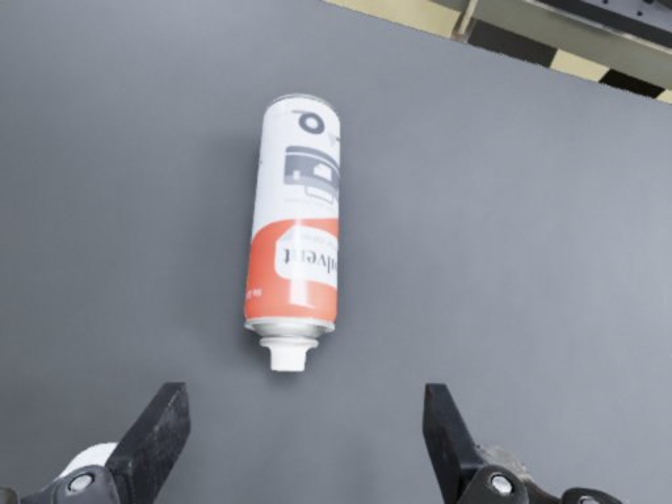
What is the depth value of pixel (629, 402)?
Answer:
22.7 cm
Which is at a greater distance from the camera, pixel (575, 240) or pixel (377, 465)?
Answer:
Pixel (575, 240)
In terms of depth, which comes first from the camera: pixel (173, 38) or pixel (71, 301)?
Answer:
Pixel (71, 301)
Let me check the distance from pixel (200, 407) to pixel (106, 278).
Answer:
10.4 cm
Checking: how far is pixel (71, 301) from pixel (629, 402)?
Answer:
35.6 cm
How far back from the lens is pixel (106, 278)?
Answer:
23.8 cm
